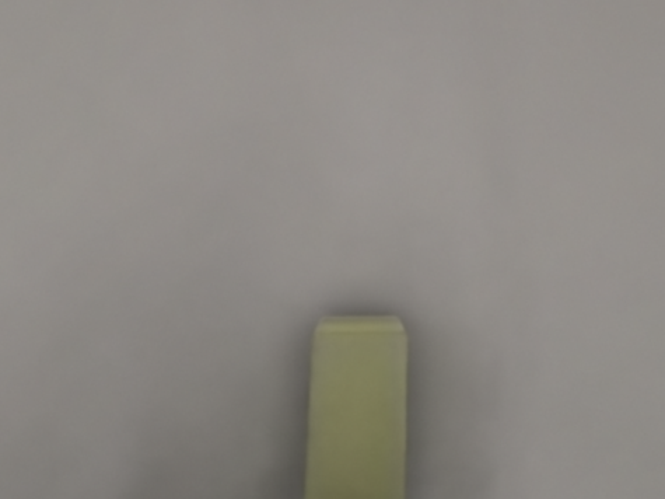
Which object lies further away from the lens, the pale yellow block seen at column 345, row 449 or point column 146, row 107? point column 146, row 107
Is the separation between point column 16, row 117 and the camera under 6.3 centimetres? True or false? false
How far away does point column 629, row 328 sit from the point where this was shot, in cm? 11.7 centimetres
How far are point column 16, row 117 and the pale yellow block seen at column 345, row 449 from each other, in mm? 111 millimetres
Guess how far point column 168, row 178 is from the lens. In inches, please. 4.9 inches
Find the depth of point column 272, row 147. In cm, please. 12.2 centimetres
